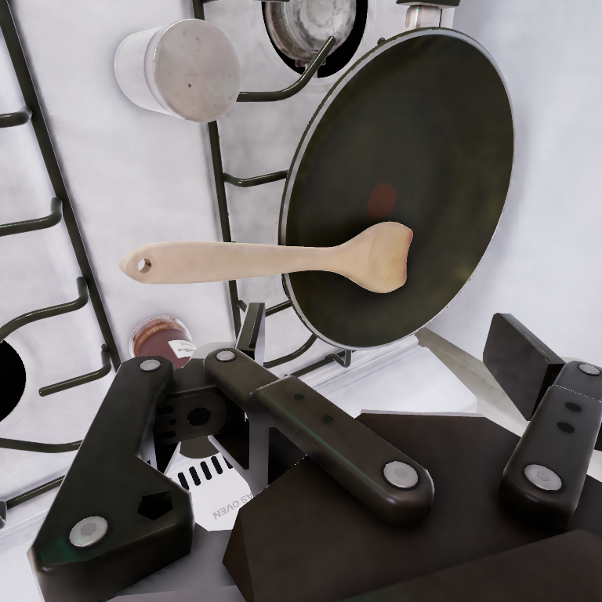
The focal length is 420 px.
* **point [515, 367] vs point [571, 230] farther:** point [571, 230]
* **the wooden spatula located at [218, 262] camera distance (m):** 0.24
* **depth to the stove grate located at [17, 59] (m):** 0.24
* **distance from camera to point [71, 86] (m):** 0.26
